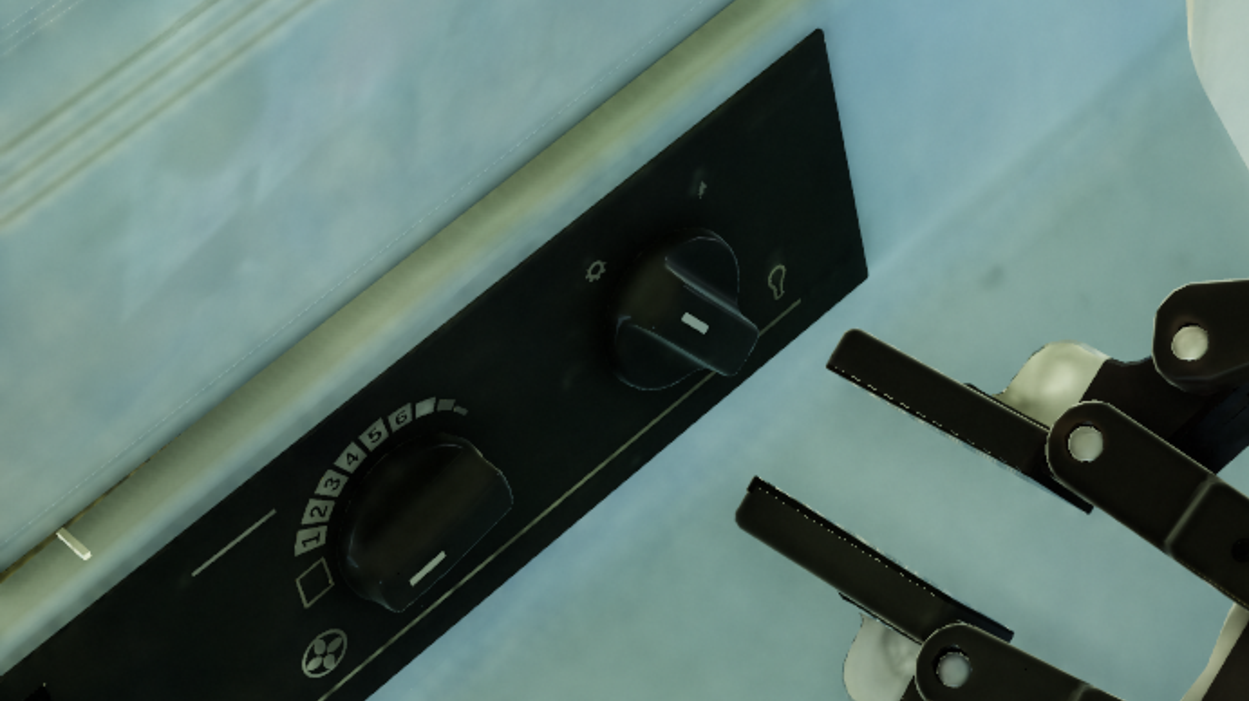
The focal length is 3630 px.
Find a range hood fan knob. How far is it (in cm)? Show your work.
Pixel: (398, 532)
Edge pixels: (347, 582), (478, 450)
Size in the image = √((478 − 347)² + (582 − 450)²) = 186 px
Actual size ≈ 2.6 cm
Depth = focal length × actual size ÷ size in the image = 3630 × 2.6 ÷ 186 = 50.7 cm
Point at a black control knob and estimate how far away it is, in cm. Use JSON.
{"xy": [660, 327], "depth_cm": 51.3}
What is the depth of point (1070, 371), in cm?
48.3
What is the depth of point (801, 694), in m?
0.544
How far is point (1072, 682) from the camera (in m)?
0.462
